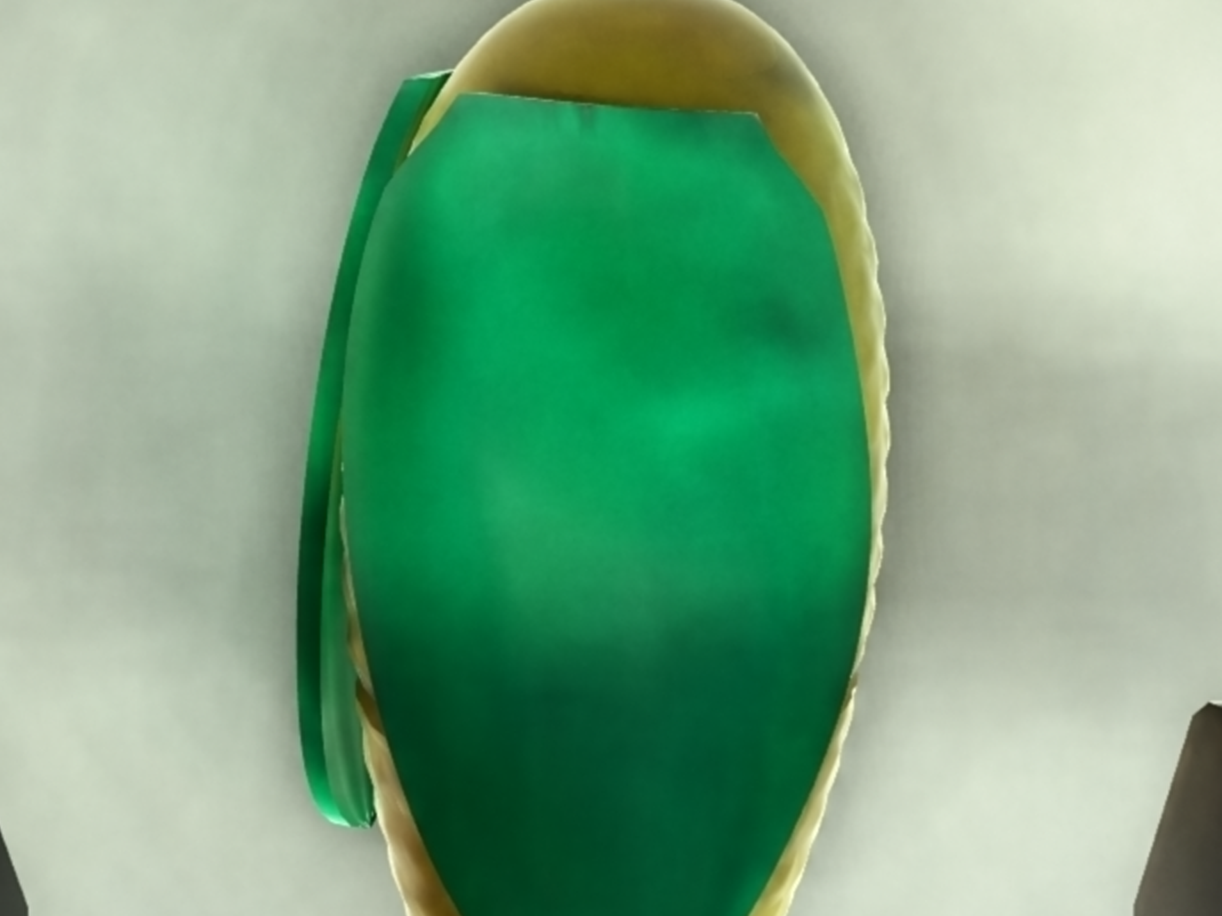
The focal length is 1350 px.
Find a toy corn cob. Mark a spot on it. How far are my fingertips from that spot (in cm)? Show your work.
Where the fingertips would meet: at (577, 716), depth: about 8.7 cm
Toy corn cob: at (497, 402), depth: about 7.5 cm
Ahead = object depth - fingertip depth = 7.5 - 8.7 = -1.2 cm
Right of the fingertips: about -0.4 cm
Down from the fingertips: about -1.9 cm
Straight-line distance = sqrt(ahead^2 + right^2 + down^2) = sqrt((-1.2)^2 + (-0.4)^2 + (-1.9)^2) = 2.3 cm
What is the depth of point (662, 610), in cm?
7.6
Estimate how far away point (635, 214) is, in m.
0.07
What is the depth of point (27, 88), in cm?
11.5
